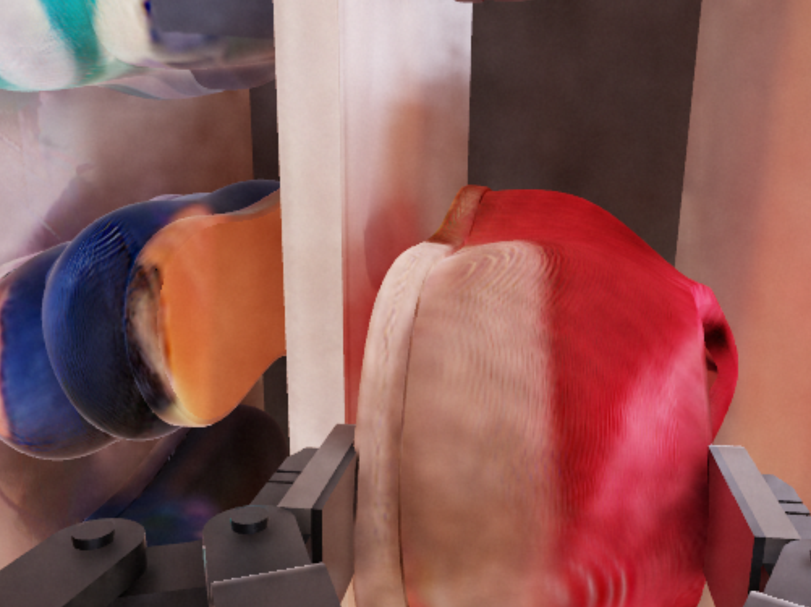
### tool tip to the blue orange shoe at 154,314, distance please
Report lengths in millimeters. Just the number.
173

